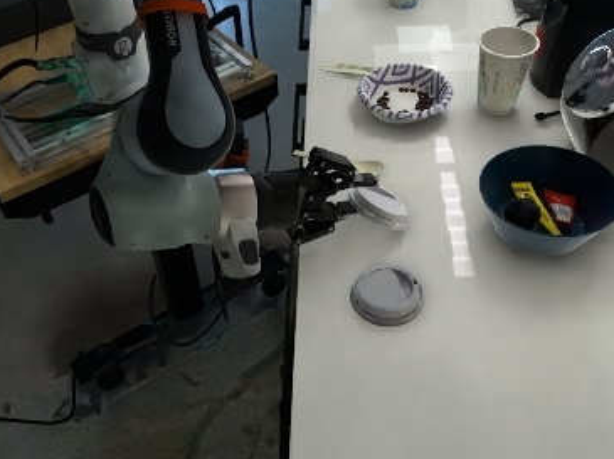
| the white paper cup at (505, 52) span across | 7.2 centimeters |
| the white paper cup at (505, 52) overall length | 13.5 centimeters |
